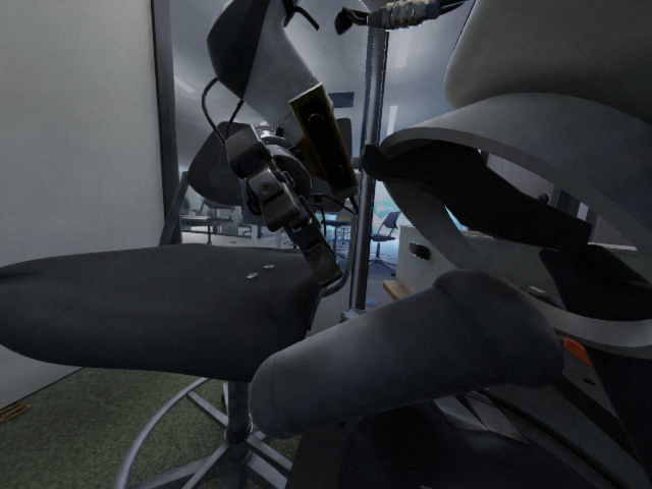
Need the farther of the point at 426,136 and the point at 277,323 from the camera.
Between the point at 426,136 and the point at 277,323, the one lying at greater depth is the point at 277,323.
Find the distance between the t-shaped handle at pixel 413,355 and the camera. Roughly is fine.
The t-shaped handle at pixel 413,355 is at a depth of 7cm.
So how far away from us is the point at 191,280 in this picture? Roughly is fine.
From the viewpoint of this photo, the point at 191,280 is 32cm away.
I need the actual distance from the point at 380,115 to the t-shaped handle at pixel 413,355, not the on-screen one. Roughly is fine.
The point at 380,115 and the t-shaped handle at pixel 413,355 are 117cm apart.
